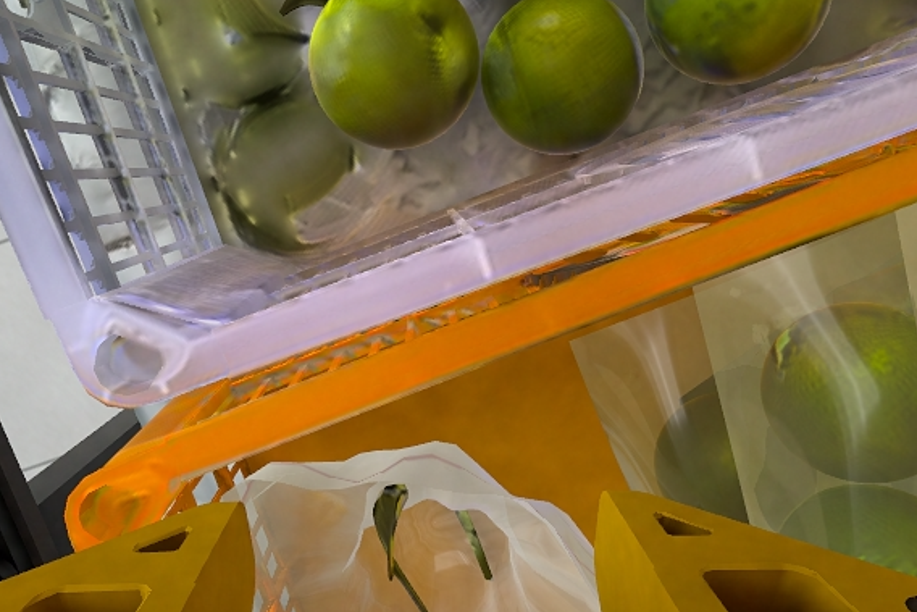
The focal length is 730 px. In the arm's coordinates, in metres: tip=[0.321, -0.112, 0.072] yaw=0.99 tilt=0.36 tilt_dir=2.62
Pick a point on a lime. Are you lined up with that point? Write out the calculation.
Lime: at (570, 89)
Going straight down, the gripper lands at: (425, 347)
Error right in the image ≈ 0.050 m
Error up in the image ≈ 0.071 m
Image right, in the arm's axes = (cos(yaw), sin(yaw)) = (cos(0.99), sin(0.99)) = (0.549, 0.836)
Image up, in the arm's axes = (-sin(yaw), cos(yaw)) = (-0.836, 0.549)
Move = error right · image right + error up · image up = 0.050 · (0.549, 0.836) + 0.071 · (-0.836, 0.549) = (-0.032, 0.081) m
Goal = tip + move = (0.321, -0.112) + (-0.032, 0.081) = (0.289, -0.031) m
Length of the move = √((-0.032)² + 0.081²) = 0.087 m
Lined up (within 0.02 m)? 0.087 ≥ 0.02, so no
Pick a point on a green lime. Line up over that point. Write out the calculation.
Green lime: at (427, 54)
Going straight down, the gripper lands at: (425, 347)
Error right in the image ≈ 0.003 m
Error up in the image ≈ 0.083 m
Image right, in the arm's axes = (cos(yaw), sin(yaw)) = (cos(0.99), sin(0.99)) = (0.549, 0.836)
Image up, in the arm's axes = (-sin(yaw), cos(yaw)) = (-0.836, 0.549)
Move = error right · image right + error up · image up = 0.003 · (0.549, 0.836) + 0.083 · (-0.836, 0.549) = (-0.068, 0.048) m
Goal = tip + move = (0.321, -0.112) + (-0.068, 0.048) = (0.253, -0.064) m
Length of the move = √((-0.068)² + 0.048²) = 0.083 m
Lined up before the move (within 0.02 m)? 0.083 ≥ 0.02, so no
